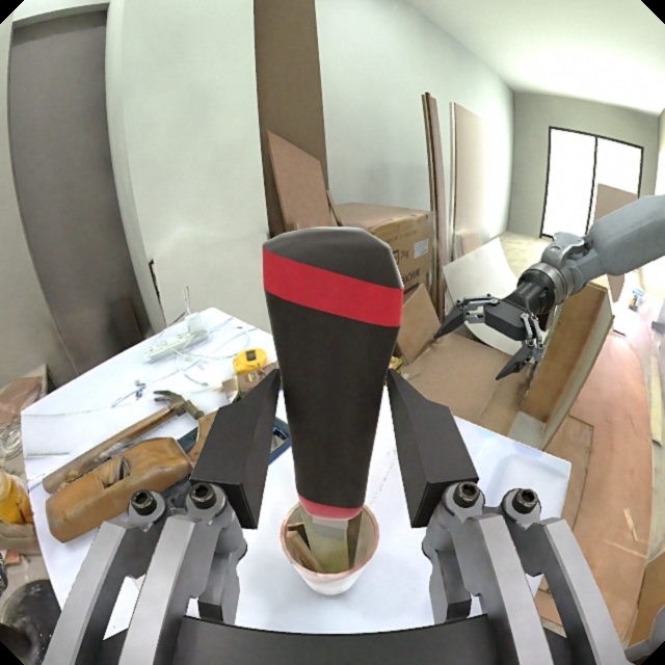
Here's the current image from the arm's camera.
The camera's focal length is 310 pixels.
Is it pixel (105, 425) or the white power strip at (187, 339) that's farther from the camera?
the white power strip at (187, 339)
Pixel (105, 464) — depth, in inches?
about 12.4 in
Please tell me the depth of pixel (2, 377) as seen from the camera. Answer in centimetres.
about 78.7 cm
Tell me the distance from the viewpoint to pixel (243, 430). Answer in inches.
about 2.9 in
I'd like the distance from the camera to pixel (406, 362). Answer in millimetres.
about 1798 mm
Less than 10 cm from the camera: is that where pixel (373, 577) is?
nope
